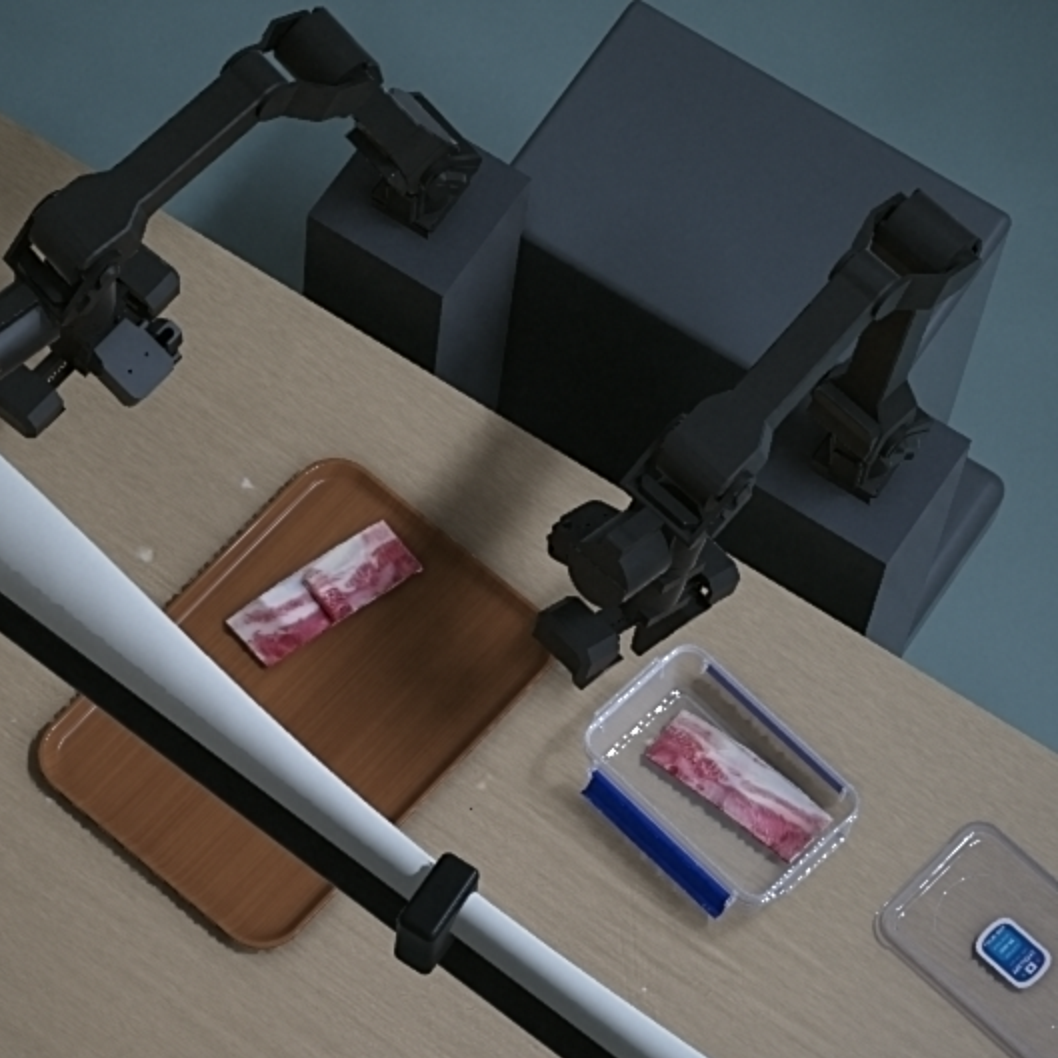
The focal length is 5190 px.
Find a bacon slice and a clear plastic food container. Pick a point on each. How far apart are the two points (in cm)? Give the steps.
Bacon slice: at (757, 797), depth ≈ 424.1 cm
Clear plastic food container: at (709, 849), depth ≈ 423.6 cm
Offset in the image plane ≈ 5.8 cm
Depth offset = 424.1 - 423.6 = 0.5 cm
Total distance = √(offset in the image plane² + depth offset²) = √(5.8² + 0.5²) = 5.8 cm
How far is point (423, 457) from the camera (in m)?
4.379
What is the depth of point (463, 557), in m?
4.329
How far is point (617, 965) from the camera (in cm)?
419.6
